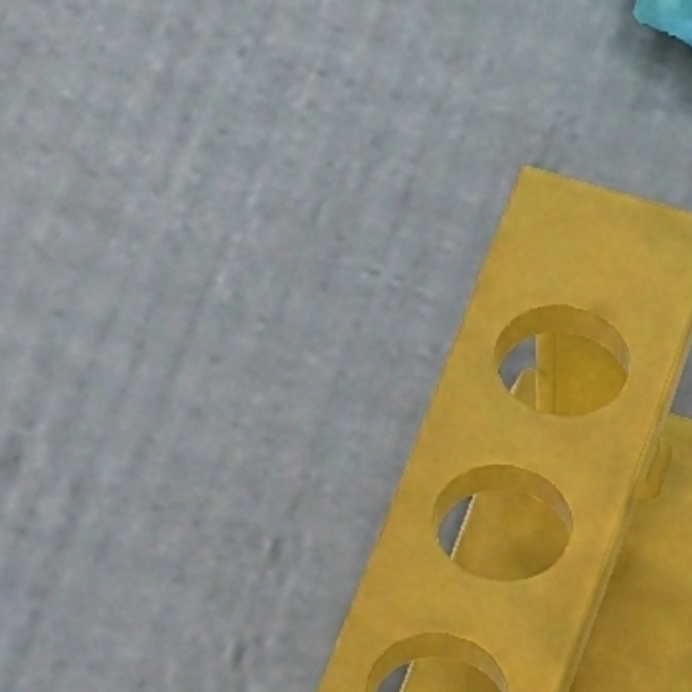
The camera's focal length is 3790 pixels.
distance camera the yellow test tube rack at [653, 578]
approximately 26.8 in
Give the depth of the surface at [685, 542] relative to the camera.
approximately 26.9 in
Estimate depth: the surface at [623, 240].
approximately 24.9 in
